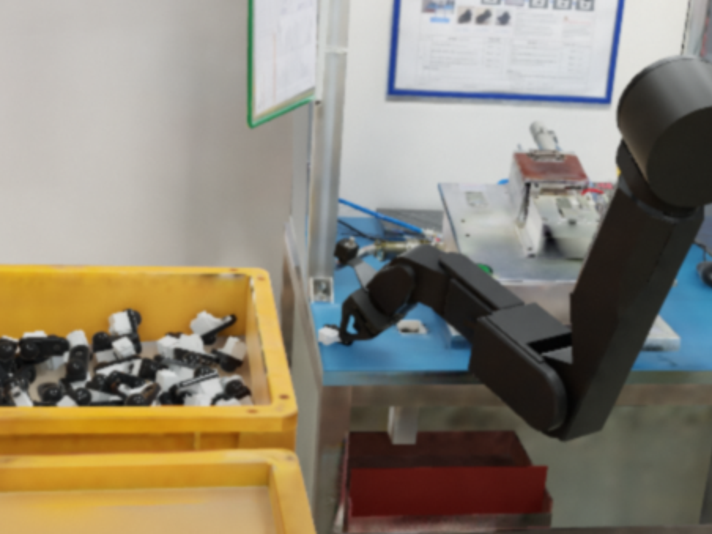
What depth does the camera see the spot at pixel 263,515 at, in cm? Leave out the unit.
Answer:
94.6
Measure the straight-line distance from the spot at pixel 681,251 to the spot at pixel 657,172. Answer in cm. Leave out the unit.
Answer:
11.9
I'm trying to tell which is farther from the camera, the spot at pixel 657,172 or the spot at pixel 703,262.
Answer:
spot at pixel 703,262
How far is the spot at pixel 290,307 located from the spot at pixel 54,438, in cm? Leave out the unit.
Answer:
136.2
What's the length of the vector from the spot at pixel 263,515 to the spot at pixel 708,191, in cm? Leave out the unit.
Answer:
56.1
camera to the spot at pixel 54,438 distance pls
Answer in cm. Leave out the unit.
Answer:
104.7
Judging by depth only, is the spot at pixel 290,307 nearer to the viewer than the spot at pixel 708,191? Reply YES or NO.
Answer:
NO
